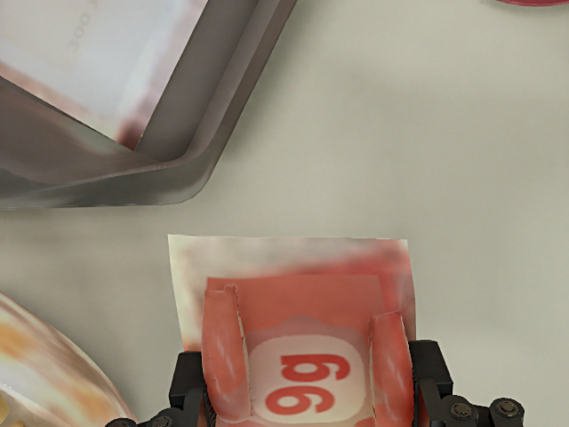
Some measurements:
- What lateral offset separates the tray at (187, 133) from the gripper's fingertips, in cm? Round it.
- 4 centimetres left.
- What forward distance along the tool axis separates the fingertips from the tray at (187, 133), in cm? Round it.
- Approx. 7 centimetres.
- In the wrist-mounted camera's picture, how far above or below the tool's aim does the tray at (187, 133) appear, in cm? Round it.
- 4 centimetres up.
